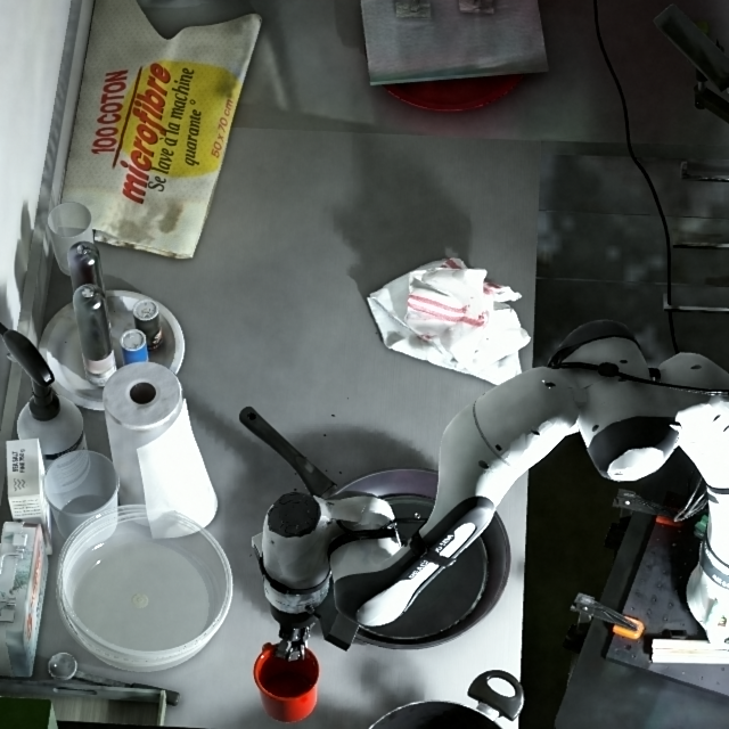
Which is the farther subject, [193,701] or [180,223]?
[180,223]

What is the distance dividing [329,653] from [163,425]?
42.5 centimetres

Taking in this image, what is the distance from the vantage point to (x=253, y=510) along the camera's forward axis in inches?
170.56

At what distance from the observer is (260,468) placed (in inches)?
172.24

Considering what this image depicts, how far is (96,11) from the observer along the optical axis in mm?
4895

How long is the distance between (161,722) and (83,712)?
0.122 metres

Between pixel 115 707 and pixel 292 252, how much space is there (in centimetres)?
86.5

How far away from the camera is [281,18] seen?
4891 millimetres

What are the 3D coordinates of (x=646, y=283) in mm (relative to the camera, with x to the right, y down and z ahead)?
(506, -146, 5085)

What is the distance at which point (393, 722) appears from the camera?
13.267 feet

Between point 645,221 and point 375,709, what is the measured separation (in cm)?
119.4

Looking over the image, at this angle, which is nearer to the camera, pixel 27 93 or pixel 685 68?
pixel 27 93

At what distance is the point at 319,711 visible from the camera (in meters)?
4.138

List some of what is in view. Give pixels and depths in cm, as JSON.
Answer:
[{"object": "red mug", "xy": [293, 682], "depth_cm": 400.1}, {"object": "spray bottle", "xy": [48, 420], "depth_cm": 423.5}, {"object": "printed cream cloth", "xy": [120, 133], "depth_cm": 471.7}, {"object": "frying pan", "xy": [376, 478], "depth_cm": 430.6}, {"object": "crumpled white towel", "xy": [459, 297], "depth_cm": 447.3}, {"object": "clear plastic bowl", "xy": [173, 597], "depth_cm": 423.4}]

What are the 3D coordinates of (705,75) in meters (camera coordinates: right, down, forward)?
(0.518, -0.439, 4.305)

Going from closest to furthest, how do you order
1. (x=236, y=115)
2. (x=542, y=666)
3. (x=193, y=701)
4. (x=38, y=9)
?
(x=193, y=701) → (x=38, y=9) → (x=236, y=115) → (x=542, y=666)

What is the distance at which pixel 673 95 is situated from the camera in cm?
478.3

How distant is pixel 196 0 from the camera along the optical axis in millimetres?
4918
